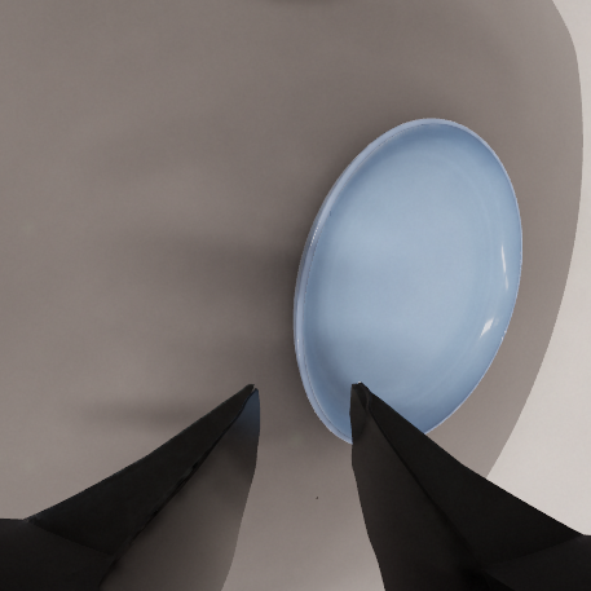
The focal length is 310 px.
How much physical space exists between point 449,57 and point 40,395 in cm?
30.7

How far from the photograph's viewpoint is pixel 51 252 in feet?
0.30

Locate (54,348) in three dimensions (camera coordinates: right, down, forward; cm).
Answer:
(-10.1, 2.0, 9.9)

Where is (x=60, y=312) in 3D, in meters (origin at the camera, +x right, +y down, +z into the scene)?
(-0.095, 0.005, 0.098)

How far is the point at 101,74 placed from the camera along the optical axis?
8.1 centimetres

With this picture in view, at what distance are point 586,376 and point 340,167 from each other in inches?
19.64

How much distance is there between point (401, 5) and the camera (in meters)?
0.12

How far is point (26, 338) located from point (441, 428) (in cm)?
32.0

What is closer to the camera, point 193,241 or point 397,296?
point 193,241

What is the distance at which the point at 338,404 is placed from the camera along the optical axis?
0.16 m

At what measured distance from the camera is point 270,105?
0.12 metres

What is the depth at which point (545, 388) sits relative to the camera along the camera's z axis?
37.2cm

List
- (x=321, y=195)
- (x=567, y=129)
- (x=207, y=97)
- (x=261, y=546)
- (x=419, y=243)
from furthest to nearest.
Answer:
1. (x=567, y=129)
2. (x=261, y=546)
3. (x=419, y=243)
4. (x=321, y=195)
5. (x=207, y=97)

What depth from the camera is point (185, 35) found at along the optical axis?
0.09 meters

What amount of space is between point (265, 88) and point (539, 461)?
611 millimetres

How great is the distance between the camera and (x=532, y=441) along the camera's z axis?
36.9cm

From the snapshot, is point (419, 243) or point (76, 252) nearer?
point (76, 252)
